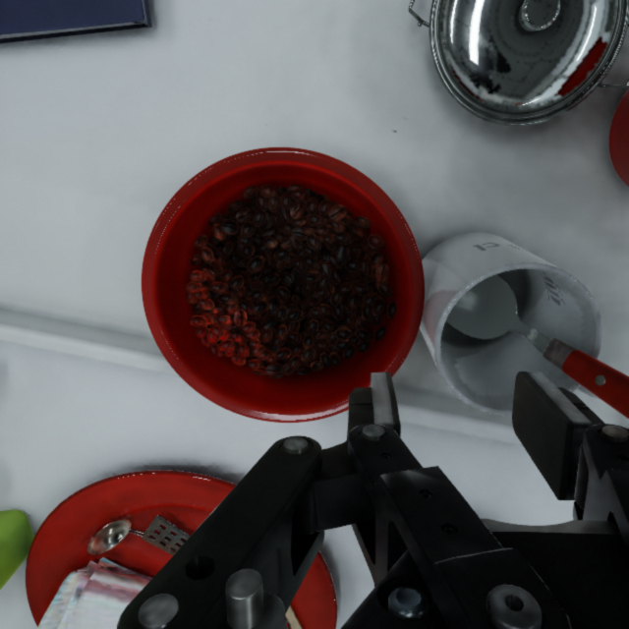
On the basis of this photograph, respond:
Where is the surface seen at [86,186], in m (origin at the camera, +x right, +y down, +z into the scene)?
(-0.151, -0.085, 0.329)

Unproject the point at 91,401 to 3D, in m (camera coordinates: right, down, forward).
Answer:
(-0.171, 0.067, 0.382)

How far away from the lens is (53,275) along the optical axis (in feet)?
1.147

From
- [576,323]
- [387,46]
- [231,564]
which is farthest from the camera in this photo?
[387,46]

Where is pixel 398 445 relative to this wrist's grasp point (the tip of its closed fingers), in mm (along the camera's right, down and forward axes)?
(-26, 2, -51)

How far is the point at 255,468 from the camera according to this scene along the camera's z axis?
10.7 centimetres

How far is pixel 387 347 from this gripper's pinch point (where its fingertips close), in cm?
13.7

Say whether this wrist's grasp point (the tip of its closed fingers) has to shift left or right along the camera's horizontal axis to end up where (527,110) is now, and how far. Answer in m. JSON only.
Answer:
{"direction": "right", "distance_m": 0.069}

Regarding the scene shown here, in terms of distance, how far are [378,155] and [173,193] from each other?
136 millimetres

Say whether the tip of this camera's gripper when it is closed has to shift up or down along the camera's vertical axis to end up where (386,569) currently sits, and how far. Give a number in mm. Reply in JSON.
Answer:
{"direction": "down", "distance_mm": 21}

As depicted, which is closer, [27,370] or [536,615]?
[536,615]

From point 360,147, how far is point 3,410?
335 millimetres

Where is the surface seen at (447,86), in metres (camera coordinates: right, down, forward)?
(0.071, -0.121, 0.265)

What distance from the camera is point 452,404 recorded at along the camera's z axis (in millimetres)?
351

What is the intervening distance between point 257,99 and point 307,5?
60 millimetres

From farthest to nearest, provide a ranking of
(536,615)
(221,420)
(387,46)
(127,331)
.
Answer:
1. (221,420)
2. (127,331)
3. (387,46)
4. (536,615)

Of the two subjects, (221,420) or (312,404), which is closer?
(312,404)

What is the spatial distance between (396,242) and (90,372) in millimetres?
250

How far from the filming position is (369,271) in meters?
0.302

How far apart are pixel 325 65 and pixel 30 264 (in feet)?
0.789

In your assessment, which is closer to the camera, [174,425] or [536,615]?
[536,615]

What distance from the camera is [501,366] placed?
30.5 cm

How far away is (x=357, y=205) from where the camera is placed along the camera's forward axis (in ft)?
0.945

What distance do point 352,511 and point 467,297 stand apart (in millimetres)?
227

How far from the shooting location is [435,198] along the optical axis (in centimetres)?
32.0

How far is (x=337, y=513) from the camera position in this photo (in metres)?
0.114

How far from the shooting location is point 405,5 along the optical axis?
0.948ft
